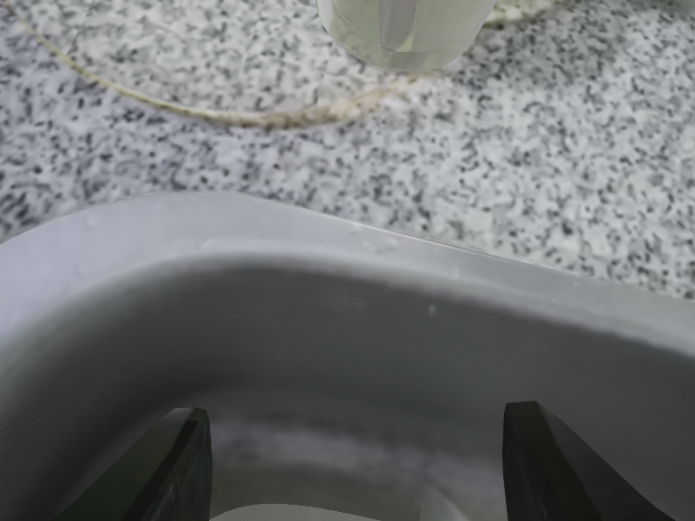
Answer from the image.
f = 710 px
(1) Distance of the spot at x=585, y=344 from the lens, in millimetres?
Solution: 252 millimetres
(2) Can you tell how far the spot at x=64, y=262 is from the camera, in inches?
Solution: 8.8 inches
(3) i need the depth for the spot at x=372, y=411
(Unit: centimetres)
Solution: 34.4 centimetres
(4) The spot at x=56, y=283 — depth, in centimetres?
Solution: 21.9 centimetres
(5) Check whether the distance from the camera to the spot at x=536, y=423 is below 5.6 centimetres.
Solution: No
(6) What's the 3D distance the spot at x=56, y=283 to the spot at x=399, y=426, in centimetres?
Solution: 18.8 centimetres
